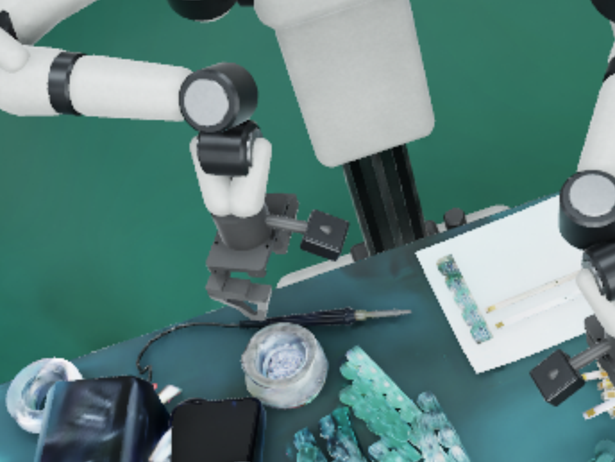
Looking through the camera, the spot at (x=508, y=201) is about 2.59 metres away.
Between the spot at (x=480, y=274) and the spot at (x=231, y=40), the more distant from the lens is the spot at (x=231, y=40).
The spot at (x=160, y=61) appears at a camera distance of 3.09 metres.
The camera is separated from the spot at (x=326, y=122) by 1.68 metres.
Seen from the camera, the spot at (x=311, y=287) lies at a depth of 1.61 metres.
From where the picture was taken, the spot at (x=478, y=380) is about 1.47 metres away.
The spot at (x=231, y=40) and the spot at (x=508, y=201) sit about 0.86 metres from each other.
